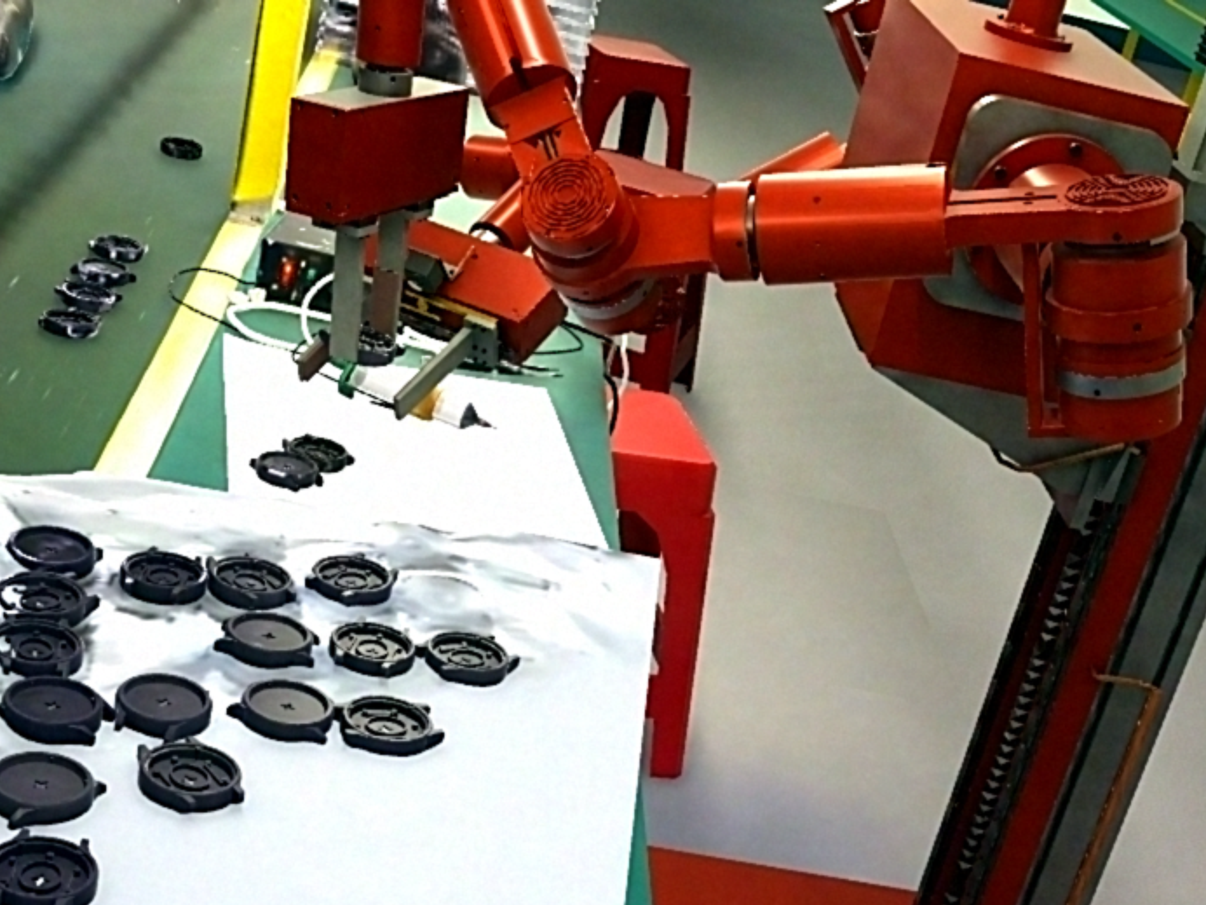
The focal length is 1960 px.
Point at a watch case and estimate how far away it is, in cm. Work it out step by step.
Pixel: (157, 569)
Edge pixels: (120, 568), (207, 585)
Span in pixels = sqrt((207 - 120)**2 + (585 - 568)**2) = 89 px
Actual span ~ 4.9 cm
Depth = focal length * actual span / span in pixels = 1960 * 4.9 / 89 = 107.9 cm
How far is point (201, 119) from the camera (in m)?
2.505
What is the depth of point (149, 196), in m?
2.167
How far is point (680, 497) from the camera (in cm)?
261.6
